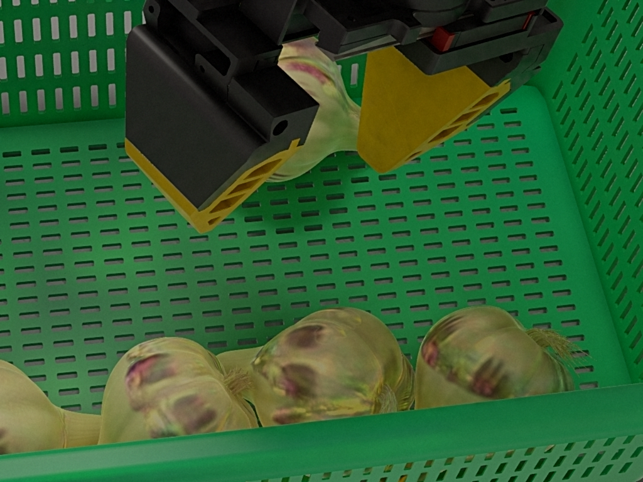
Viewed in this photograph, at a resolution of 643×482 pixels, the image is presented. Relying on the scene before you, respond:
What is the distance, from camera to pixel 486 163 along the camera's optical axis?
0.873 meters

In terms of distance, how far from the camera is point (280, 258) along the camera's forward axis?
83.6cm

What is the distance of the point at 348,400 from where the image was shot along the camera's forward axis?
734 millimetres

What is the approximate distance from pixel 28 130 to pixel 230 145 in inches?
10.75

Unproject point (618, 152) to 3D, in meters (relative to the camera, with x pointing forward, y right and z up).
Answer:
(0.830, 0.120, 0.036)

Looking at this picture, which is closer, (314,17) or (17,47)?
(314,17)

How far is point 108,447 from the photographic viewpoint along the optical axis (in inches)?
25.91

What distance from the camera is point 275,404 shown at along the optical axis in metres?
0.745

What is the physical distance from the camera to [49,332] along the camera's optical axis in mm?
805

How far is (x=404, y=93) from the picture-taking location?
71.4cm

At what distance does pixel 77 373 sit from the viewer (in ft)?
2.610

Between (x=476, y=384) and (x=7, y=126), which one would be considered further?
(x=7, y=126)

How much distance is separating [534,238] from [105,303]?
180mm

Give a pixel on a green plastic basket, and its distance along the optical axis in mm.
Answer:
[611, 418], 680 mm

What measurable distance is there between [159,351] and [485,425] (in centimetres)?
13.1

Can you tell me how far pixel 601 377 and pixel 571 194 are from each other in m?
0.092

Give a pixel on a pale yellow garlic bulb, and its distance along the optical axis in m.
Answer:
[460,350], 0.750 m

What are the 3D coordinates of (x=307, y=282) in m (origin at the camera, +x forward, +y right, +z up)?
(0.830, -0.006, -0.017)

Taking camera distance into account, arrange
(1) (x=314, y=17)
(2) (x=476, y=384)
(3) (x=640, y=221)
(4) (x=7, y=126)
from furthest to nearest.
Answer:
(4) (x=7, y=126) → (3) (x=640, y=221) → (2) (x=476, y=384) → (1) (x=314, y=17)
